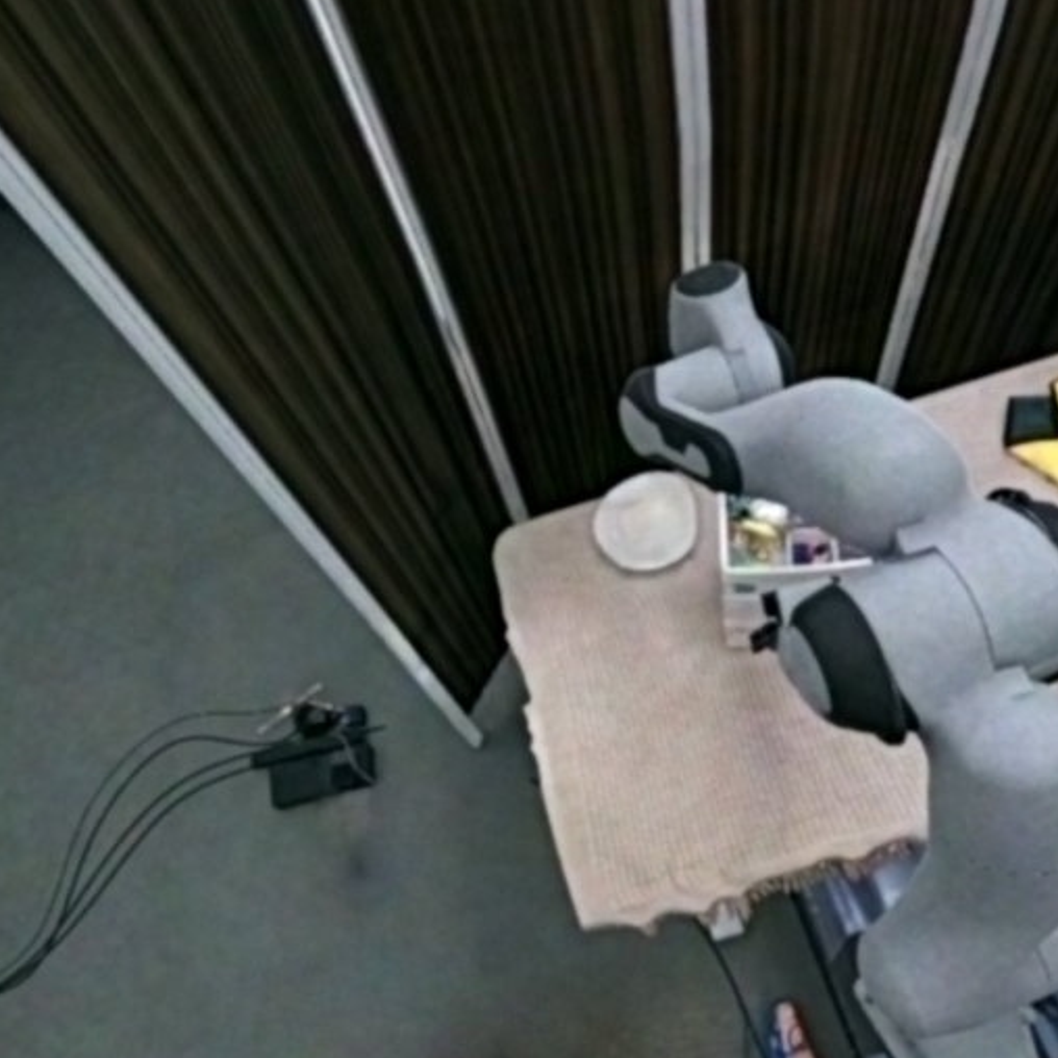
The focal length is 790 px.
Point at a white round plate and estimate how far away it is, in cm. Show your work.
Location: (623, 530)
Opposite edges: (594, 521), (695, 521)
Apparent size = 695 − 594 = 101 px
Real size ≈ 17.8 cm
Depth = focal length × real size / apparent size = 790 × 17.8 / 101 = 139.2 cm
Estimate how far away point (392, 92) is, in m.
1.074
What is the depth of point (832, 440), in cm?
56.3
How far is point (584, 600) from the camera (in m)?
1.362
